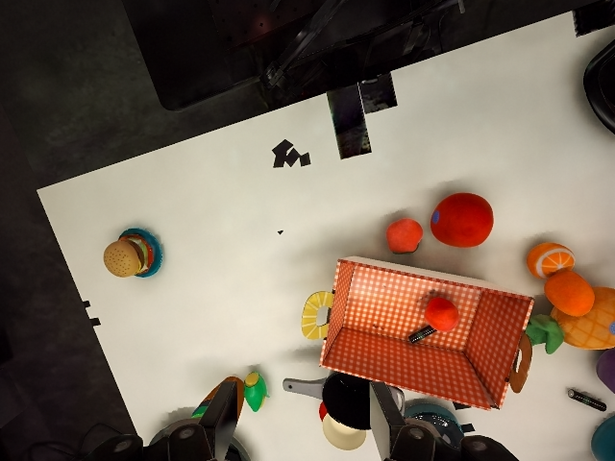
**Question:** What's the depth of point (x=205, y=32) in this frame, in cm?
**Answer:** 47 cm

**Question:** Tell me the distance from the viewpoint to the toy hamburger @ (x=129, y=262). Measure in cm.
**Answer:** 55 cm

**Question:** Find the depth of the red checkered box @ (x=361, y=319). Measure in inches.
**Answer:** 22 in

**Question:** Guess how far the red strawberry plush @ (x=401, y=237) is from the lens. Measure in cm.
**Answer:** 48 cm

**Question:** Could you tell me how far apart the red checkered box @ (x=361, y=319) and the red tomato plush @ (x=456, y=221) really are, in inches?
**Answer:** 9 in

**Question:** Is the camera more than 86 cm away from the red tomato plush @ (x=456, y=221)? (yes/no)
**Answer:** no

